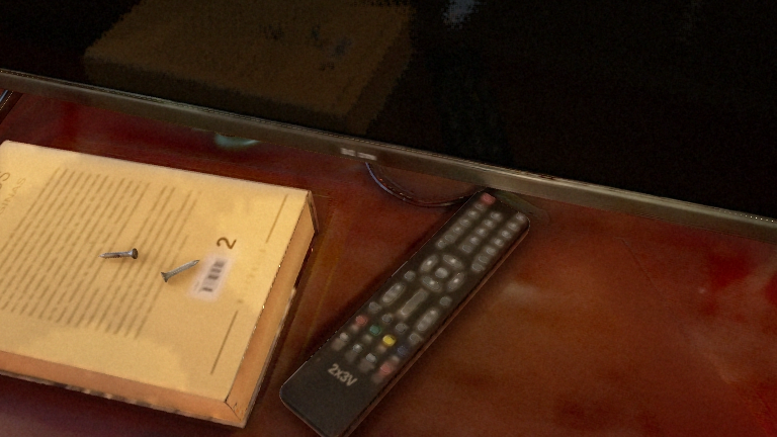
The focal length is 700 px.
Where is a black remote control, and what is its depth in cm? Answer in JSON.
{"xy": [379, 332], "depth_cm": 43.5}
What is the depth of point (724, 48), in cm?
34.3
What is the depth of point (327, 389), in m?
0.412
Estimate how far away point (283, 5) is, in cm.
40.6
